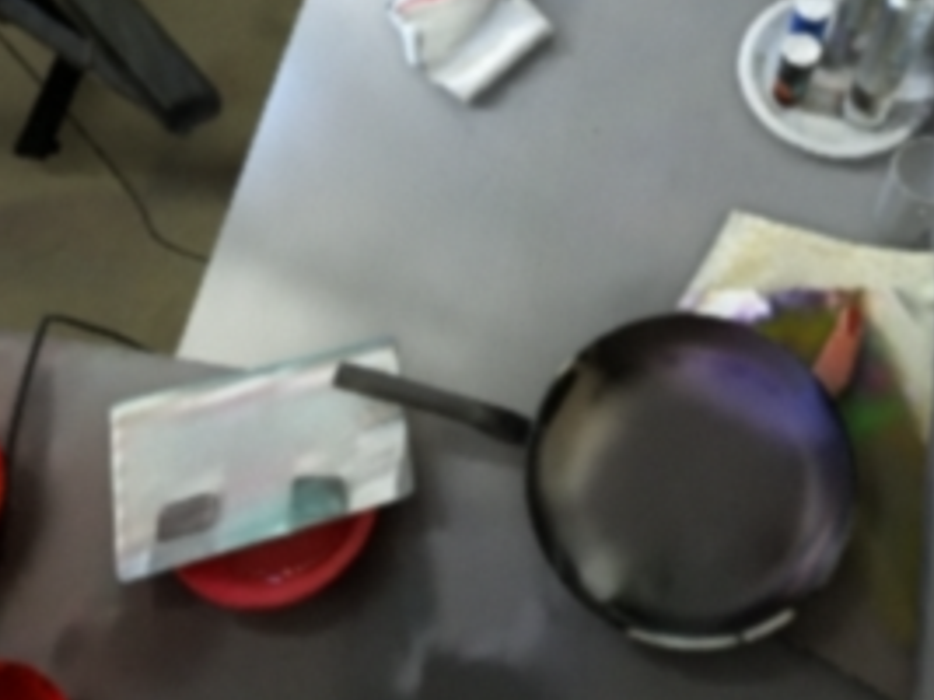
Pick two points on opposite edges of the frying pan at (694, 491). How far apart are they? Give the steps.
Actual size: about 27.8 cm
Opposite edges: (532, 531), (720, 316)
Size in pixels = sqrt((720 - 532)^2 + (531 - 316)^2) = 286 px
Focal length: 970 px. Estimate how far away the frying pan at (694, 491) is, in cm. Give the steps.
Distance = focal length * actual size / size in pixels = 970 * 27.8 / 286 = 94.3 cm
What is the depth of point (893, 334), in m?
0.997
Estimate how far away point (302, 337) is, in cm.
104.7
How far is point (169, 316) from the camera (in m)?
2.049
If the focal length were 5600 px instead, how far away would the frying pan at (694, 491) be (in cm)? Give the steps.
Distance = focal length * actual size / size in pixels = 5600 * 27.8 / 286 = 544.3 cm
